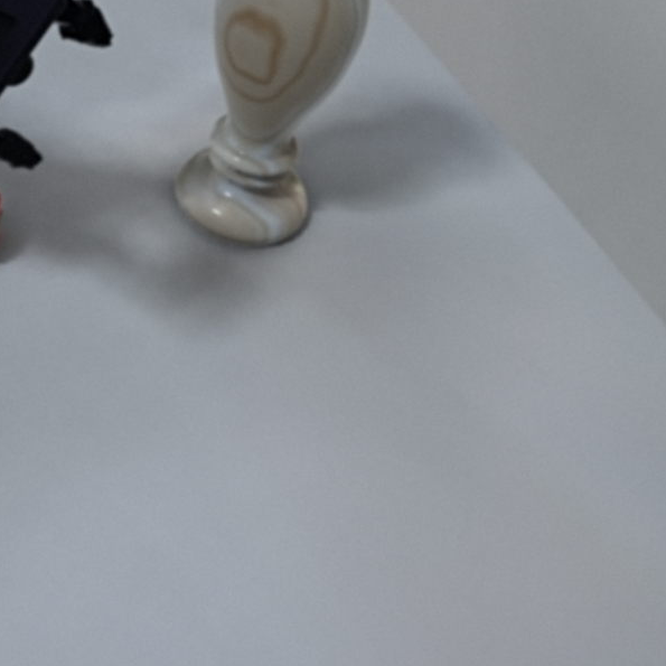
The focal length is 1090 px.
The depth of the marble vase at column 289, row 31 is 48.5 cm.
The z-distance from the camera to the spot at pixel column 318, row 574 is 46.7 cm.
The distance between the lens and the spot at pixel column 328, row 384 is 53.8 cm.
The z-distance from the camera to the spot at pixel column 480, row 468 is 53.0 cm.
